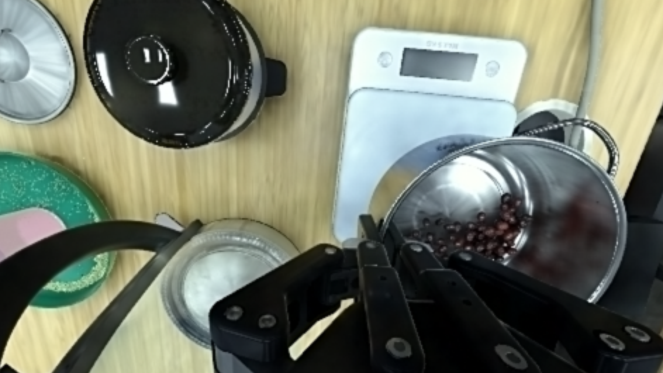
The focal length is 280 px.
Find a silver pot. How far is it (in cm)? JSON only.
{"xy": [579, 187], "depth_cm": 14.7}
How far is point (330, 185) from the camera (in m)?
0.298
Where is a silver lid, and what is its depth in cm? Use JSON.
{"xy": [17, 55], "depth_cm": 26.7}
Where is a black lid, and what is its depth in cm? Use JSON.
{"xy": [135, 45], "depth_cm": 17.9}
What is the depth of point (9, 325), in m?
0.137
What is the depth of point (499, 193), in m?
0.189
